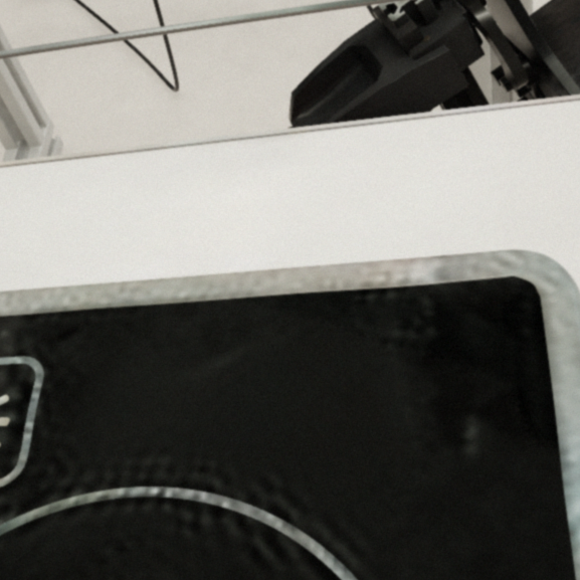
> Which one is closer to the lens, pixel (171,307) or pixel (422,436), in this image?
pixel (422,436)
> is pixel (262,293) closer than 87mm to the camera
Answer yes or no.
No.
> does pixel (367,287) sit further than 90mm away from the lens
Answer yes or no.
Yes.
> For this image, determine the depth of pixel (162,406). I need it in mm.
194
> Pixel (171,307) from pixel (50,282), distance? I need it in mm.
33
